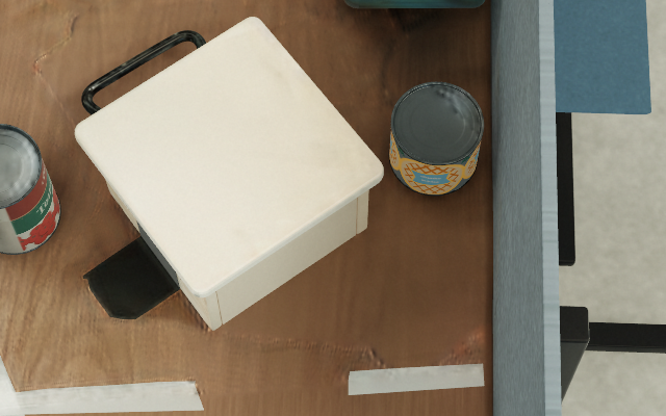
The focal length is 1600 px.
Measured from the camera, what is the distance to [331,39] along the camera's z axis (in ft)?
3.926

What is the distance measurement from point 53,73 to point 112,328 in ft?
0.679

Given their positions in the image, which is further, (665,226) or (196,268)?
(665,226)

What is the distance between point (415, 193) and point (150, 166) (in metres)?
0.206

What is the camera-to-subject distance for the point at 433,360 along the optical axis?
1.095 metres

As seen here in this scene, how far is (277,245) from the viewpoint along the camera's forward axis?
3.354 feet

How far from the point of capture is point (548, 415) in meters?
0.796

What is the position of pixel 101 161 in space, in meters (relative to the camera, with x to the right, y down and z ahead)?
(-0.151, -0.030, 1.045)

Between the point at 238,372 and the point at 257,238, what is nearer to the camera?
the point at 257,238

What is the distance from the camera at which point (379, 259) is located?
1.125 metres

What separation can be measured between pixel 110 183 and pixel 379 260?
0.666 feet

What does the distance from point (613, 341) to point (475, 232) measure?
2.256 feet

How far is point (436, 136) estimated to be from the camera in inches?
43.57

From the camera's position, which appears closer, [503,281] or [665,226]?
[503,281]

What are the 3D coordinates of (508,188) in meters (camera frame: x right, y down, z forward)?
(0.113, -0.012, 1.031)

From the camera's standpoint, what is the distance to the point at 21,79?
1.184 metres

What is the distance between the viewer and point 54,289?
3.663 feet
